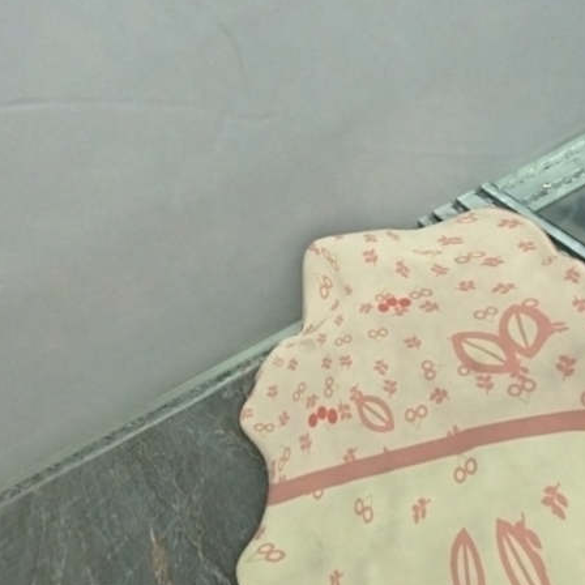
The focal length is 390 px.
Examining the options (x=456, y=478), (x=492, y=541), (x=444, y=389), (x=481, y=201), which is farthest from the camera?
(x=481, y=201)

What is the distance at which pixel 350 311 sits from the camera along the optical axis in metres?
0.34

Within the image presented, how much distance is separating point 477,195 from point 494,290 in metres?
0.14

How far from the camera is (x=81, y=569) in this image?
32.1 cm

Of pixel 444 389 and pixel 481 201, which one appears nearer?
pixel 444 389

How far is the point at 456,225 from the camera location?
1.197 ft

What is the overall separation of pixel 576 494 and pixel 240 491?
220mm

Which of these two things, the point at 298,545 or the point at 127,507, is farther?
the point at 127,507

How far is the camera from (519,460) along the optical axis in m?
0.24

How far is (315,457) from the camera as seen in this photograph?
0.28 metres

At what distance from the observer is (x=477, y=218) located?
0.36 metres

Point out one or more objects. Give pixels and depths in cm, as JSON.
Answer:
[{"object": "cream cloth", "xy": [489, 442], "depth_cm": 25.2}]

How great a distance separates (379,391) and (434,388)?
39 mm

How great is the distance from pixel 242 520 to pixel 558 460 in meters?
0.21

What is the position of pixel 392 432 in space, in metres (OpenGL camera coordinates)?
(0.069, -0.094, -0.276)

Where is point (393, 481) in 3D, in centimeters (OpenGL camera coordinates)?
(6.5, -11.8, -26.0)

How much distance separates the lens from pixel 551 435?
0.24 meters

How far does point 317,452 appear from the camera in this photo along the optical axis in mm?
285
